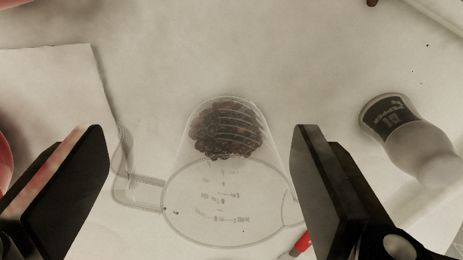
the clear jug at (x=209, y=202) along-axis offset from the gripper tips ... 6.1 cm
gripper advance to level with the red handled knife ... 10.3 cm
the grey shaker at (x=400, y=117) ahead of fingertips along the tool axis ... 8.5 cm
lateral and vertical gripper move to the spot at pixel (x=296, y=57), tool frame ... 6.4 cm right, then 1.2 cm down
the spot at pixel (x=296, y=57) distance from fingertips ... 13.0 cm
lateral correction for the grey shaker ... right
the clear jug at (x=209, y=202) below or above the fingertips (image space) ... below
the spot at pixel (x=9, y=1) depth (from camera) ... 14.5 cm
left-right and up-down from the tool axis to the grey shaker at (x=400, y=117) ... 13.8 cm right, then 4.8 cm down
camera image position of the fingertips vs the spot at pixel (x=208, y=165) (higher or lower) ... higher
